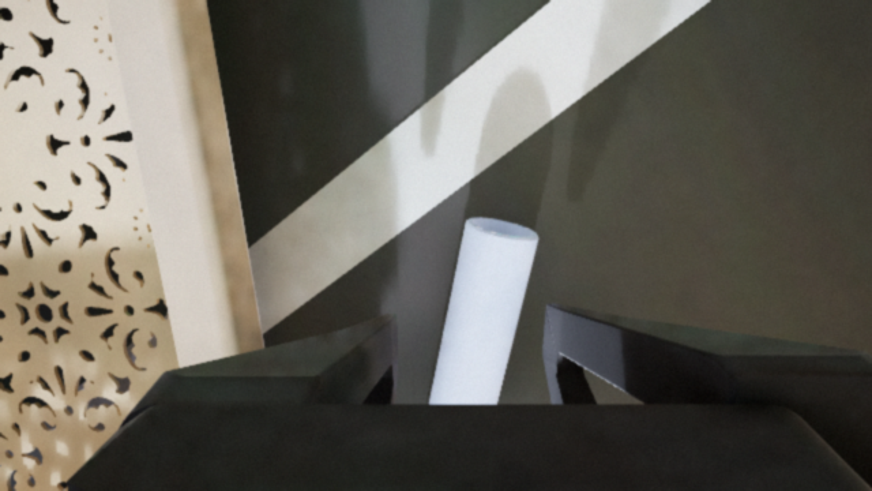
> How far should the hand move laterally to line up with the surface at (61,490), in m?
left by 0.14 metres
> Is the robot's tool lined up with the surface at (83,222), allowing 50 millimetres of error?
no
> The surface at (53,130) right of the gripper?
no
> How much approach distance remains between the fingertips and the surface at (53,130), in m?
roughly 0.04 metres
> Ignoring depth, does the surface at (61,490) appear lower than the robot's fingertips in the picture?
yes
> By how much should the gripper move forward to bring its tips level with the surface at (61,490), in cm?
roughly 3 centimetres
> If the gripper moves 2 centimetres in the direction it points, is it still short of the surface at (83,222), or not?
yes
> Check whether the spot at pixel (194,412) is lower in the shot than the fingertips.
yes
